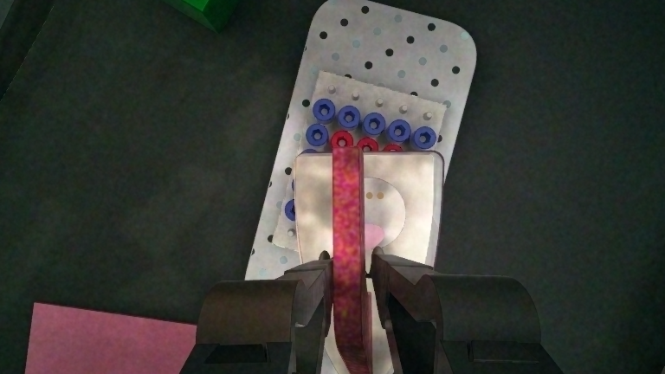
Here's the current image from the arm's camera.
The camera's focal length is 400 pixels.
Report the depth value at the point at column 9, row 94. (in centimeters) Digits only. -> 29.2
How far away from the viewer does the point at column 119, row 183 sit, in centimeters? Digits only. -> 29.2
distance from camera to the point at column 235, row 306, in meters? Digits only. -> 0.080
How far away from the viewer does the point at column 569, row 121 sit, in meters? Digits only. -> 0.286
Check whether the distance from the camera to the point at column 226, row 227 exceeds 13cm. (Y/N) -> Y
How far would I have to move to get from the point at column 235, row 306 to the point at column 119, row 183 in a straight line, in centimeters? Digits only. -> 25.3
